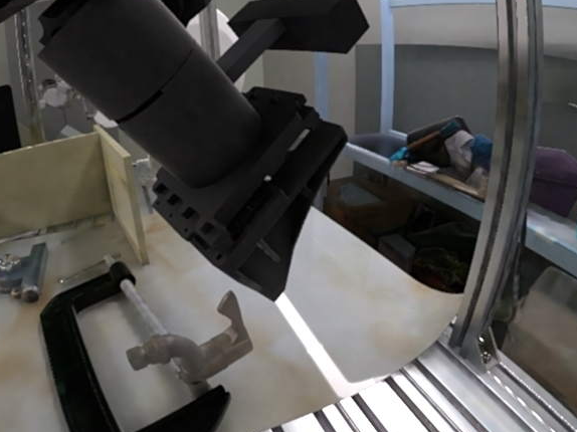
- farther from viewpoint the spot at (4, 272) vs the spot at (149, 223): The spot at (149, 223)
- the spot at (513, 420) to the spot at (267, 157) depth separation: 8 cm
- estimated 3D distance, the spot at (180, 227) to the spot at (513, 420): 34 cm
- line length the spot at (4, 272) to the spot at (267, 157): 48 cm
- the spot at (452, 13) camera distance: 147 cm
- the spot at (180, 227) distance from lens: 18 cm
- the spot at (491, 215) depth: 28 cm
